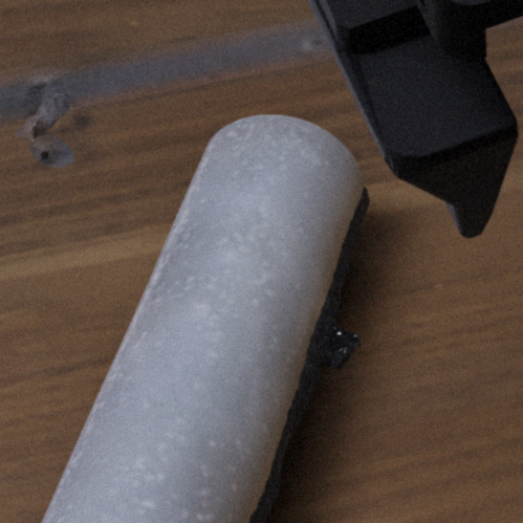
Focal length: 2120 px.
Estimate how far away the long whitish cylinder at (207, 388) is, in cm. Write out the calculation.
True span ≈ 4.5 cm
Endpoints: (118, 350), (295, 427)
Span in pixels = sqrt((295 - 118)^2 + (427 - 350)^2) = 193 px
Depth = focal length * true span / span in pixels = 2120 * 4.5 / 193 = 49.4 cm
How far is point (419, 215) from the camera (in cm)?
58.3
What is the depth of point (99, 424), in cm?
47.4
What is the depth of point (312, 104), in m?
0.62
